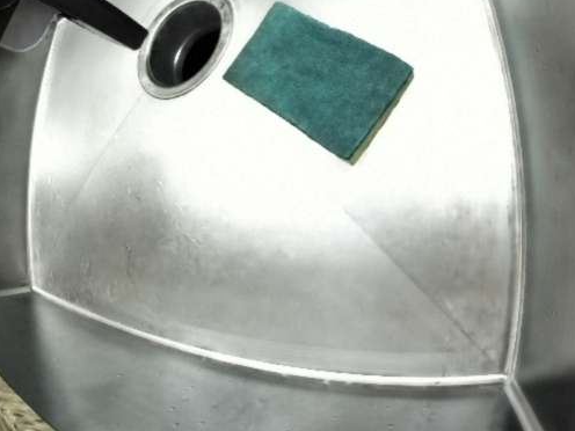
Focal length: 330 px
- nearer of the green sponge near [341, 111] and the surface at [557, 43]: the surface at [557, 43]
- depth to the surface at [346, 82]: 7.3 inches
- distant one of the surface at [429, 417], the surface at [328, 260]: the surface at [328, 260]
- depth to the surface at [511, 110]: 6.3 inches
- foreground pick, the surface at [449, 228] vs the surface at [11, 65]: the surface at [449, 228]
